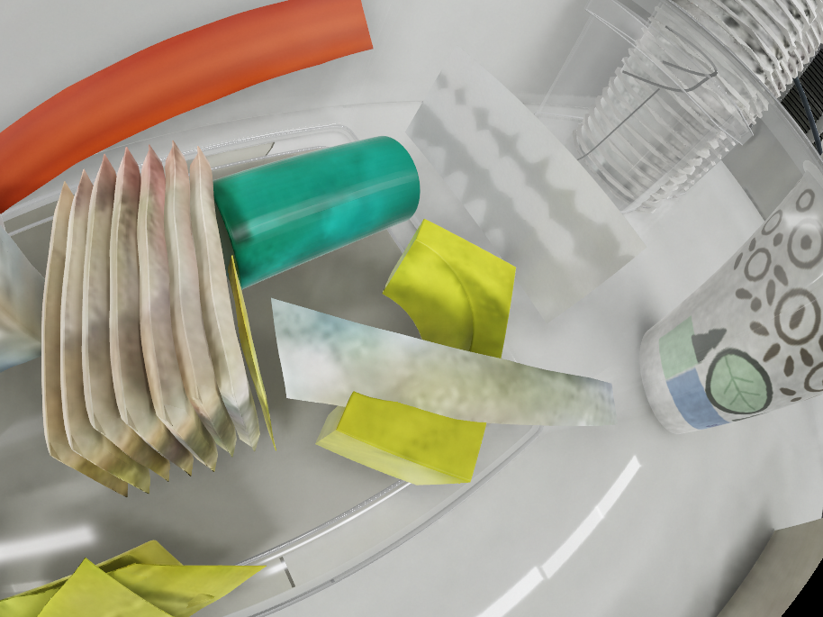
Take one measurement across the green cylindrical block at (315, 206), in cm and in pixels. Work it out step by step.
Actual span ≈ 2.8 cm
Opposite edges: (300, 155), (330, 252)
Span in pixels = √((330 - 300)² + (252 - 155)²) = 102 px
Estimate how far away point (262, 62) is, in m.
0.10
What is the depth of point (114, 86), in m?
0.09
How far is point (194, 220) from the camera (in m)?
0.08
